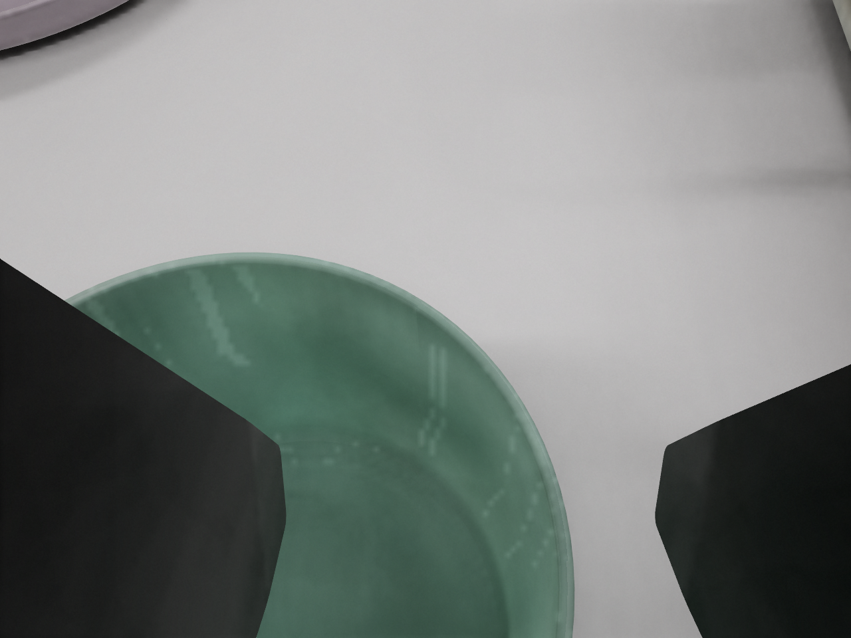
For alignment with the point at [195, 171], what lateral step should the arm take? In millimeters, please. left 86 mm
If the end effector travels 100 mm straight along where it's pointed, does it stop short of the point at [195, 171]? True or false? true
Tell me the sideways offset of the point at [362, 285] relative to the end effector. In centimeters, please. left 1.8 cm
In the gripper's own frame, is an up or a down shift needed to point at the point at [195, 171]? down
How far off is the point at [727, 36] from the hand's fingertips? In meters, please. 0.253 m
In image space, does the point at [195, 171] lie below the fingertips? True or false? false
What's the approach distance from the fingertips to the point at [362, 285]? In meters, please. 0.065 m
